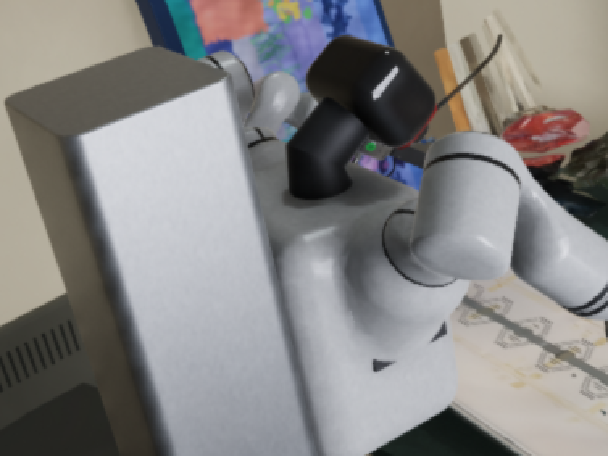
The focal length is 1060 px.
- Camera-to-red plastic bag seen at (524, 134) range?
1) 7.25 metres
2) 0.99 metres
3) 1.92 metres
4) 3.73 metres
- 3)
- Which is farther out, point (60, 216) or point (458, 347)?
1) point (458, 347)
2) point (60, 216)
- 1)
- Quick sanity check: point (552, 260) more than 0.42 metres out from the camera?
1) Yes
2) No
- 1)
- Say the depth of point (365, 50).
1) 0.16 metres
2) 1.04 metres
3) 0.56 metres
4) 0.30 metres
- 2)
- Measure the red plastic bag seen at (524, 134) to point (479, 339), straight line.
1) 1.02 metres
2) 0.52 metres
3) 0.26 metres
- 2)
- Estimate depth: point (428, 347).
1) 1.96 metres
2) 1.07 metres
- 2)
